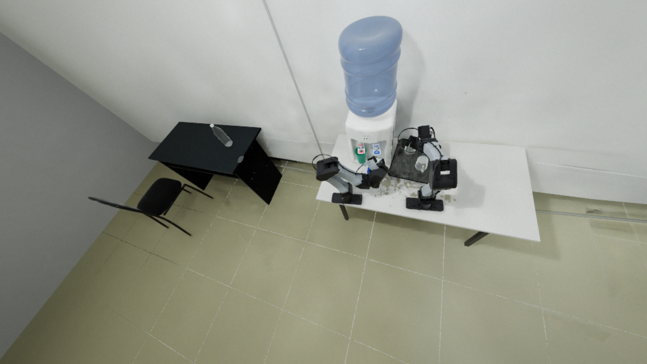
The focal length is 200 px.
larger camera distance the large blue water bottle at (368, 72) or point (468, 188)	Point (468, 188)
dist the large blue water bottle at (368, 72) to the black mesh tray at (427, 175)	76.6 cm
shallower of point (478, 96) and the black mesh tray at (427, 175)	Point (478, 96)
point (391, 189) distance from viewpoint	130.5 cm
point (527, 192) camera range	111.2 cm
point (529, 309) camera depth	139.6 cm
